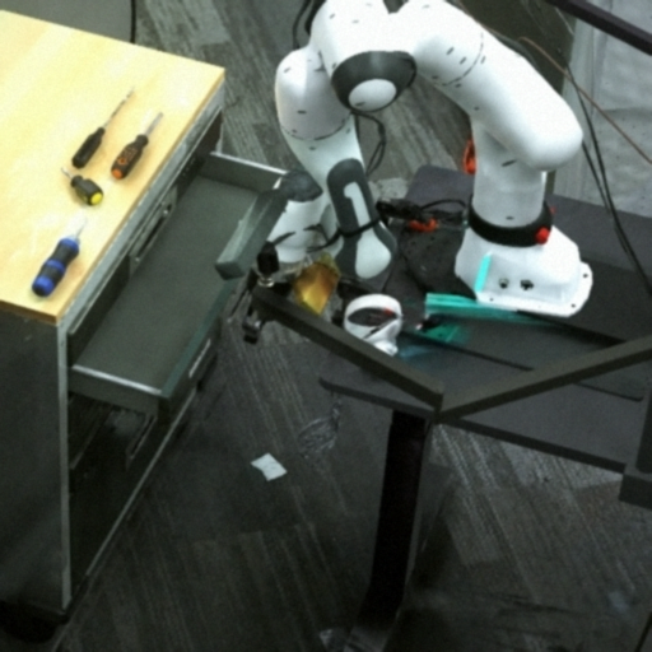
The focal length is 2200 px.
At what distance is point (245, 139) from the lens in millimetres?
5140

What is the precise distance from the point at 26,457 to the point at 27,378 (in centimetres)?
18.3

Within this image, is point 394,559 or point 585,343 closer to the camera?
point 585,343

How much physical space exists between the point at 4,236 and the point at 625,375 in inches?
39.73

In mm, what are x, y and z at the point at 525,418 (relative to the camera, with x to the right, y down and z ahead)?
(306, 142, 3376)

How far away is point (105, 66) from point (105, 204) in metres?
0.380

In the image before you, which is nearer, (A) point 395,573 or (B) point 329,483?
(A) point 395,573

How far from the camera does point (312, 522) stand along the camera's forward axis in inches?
168.01

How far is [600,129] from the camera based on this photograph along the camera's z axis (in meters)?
4.455

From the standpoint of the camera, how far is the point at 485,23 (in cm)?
481.7

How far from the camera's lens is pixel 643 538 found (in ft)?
14.078

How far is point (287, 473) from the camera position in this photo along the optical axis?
436.1 cm

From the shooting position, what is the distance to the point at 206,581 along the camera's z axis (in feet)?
13.589

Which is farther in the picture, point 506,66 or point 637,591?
point 637,591

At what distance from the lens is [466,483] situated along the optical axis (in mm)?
4370

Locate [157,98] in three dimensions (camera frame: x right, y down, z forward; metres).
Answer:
(-0.291, -0.393, 3.793)

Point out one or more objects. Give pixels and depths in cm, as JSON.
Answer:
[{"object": "orange black dotted screwdriver", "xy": [127, 157], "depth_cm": 362.3}, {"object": "hand controller", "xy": [387, 330], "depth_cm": 342.0}]

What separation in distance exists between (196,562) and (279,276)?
35.58 inches
